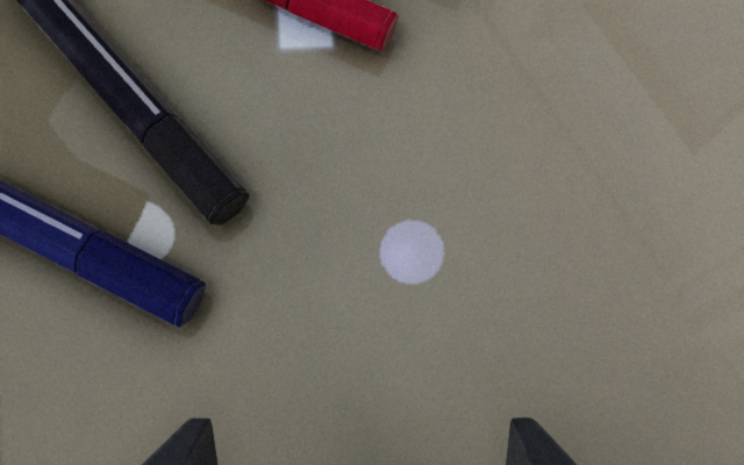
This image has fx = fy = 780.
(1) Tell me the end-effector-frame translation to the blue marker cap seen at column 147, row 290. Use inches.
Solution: left by 1.9 inches, then down by 0.5 inches, then forward by 2.3 inches
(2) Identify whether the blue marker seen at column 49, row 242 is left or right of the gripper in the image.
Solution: left
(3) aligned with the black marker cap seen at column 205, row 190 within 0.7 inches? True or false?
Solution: false
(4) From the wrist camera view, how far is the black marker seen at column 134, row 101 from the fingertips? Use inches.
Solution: 4.3 inches
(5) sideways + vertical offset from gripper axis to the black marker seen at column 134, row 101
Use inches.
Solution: left by 2.1 inches, then up by 0.7 inches
